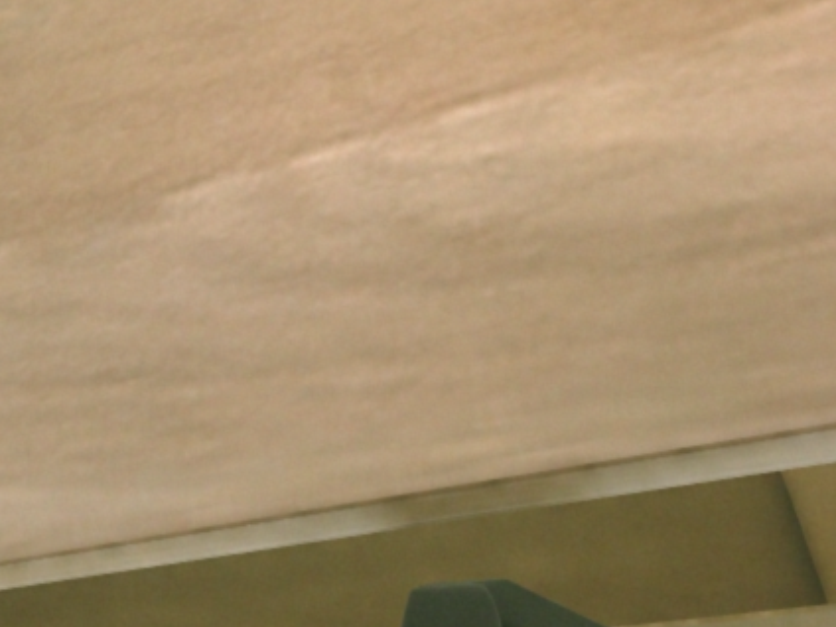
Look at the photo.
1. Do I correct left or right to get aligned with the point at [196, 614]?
Left
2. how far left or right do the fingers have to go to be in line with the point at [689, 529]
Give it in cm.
9 cm to the right
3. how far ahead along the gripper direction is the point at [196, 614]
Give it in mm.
143 mm
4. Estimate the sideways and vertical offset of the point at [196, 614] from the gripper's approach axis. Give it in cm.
7 cm to the left and 5 cm down
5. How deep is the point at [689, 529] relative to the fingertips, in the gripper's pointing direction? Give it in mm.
85 mm
